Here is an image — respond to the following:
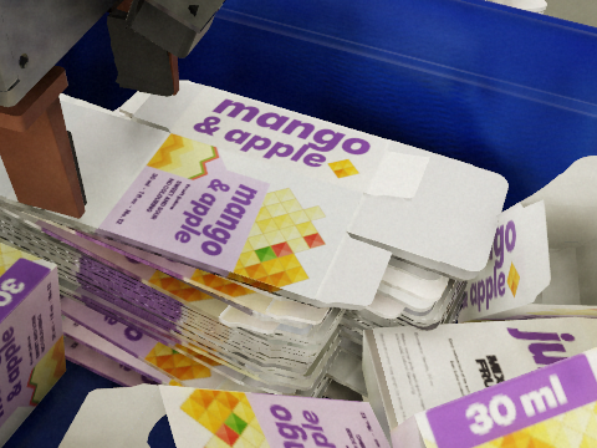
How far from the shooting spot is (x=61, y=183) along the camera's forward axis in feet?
1.055

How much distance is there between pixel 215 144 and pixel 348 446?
5.81 inches

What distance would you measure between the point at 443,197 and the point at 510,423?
0.475 feet

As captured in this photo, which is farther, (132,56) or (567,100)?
(567,100)

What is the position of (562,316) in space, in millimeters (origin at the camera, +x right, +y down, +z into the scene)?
(118, 41, 390)

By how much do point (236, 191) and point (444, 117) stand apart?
4.92 inches

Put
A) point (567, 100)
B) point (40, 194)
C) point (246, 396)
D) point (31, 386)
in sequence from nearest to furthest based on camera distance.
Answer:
point (246, 396) < point (40, 194) < point (31, 386) < point (567, 100)

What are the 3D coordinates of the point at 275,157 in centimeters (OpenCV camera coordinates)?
(-1.0, -2.9, 38.8)

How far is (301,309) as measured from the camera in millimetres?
343

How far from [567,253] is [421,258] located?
0.120 metres

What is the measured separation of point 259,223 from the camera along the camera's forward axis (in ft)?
1.175

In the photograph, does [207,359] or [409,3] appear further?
[409,3]

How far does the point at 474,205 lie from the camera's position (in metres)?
0.380

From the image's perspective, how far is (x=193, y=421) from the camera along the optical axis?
0.285m

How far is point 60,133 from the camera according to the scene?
30.6 cm

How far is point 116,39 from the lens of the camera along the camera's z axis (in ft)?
1.231

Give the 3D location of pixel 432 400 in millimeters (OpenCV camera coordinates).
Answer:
(51, 67, 336)

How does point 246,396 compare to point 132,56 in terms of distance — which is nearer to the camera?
point 246,396

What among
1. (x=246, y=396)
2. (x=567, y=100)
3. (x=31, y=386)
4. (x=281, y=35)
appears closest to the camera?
(x=246, y=396)

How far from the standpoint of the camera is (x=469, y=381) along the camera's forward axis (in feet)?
1.131

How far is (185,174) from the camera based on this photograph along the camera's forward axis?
0.375 metres

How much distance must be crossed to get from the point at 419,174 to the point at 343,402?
0.112m

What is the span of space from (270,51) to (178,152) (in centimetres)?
9.5
